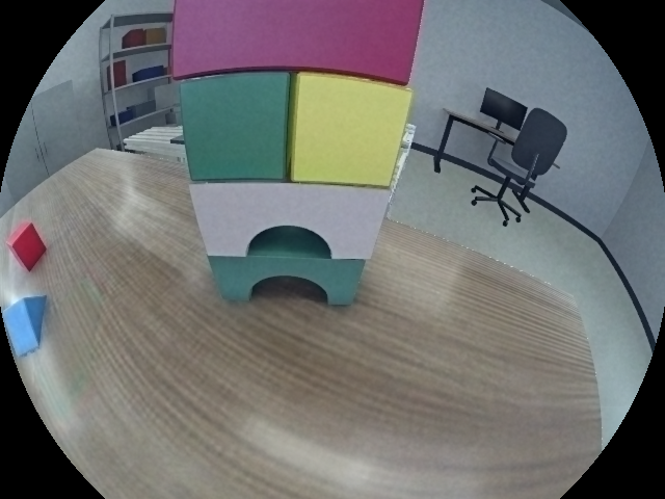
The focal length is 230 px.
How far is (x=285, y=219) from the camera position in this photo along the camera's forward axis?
0.070m

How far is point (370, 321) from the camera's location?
0.101 m

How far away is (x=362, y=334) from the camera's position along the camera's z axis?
0.095 metres

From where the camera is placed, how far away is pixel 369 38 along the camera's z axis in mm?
37

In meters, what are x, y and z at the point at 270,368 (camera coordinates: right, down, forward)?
(-0.024, 0.046, 0.079)

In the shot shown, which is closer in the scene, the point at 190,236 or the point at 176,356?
the point at 176,356

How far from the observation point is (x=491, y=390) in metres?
0.075

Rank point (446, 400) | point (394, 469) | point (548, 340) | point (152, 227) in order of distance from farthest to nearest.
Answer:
point (152, 227), point (548, 340), point (446, 400), point (394, 469)

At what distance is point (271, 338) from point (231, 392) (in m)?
0.028

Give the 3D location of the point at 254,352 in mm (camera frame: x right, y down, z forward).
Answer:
(-31, 41, 83)

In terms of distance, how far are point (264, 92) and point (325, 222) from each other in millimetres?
42

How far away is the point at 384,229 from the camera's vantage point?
0.155 m

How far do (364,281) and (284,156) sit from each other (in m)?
0.079

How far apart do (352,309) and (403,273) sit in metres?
0.039

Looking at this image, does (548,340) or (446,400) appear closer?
(446,400)

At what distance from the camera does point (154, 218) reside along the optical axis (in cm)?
13.4

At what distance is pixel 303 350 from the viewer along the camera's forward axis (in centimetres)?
8.7
